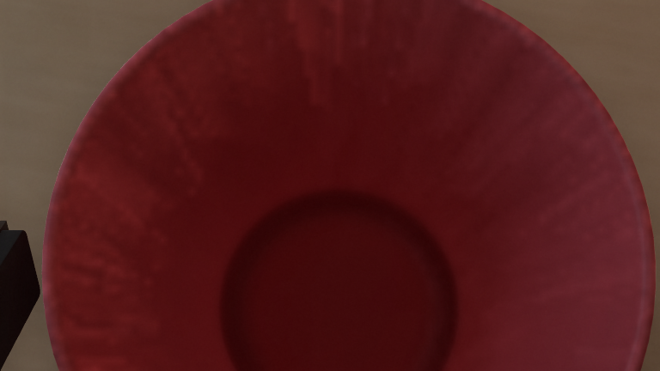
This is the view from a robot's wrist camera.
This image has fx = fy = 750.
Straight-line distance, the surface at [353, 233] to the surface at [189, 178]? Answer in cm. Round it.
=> 6 cm
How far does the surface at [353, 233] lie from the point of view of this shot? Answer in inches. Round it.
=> 7 in
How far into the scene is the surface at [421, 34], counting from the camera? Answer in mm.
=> 112 mm
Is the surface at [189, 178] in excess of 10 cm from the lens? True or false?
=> true
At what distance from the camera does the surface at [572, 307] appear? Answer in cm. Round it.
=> 11 cm
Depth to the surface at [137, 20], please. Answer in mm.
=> 193 mm
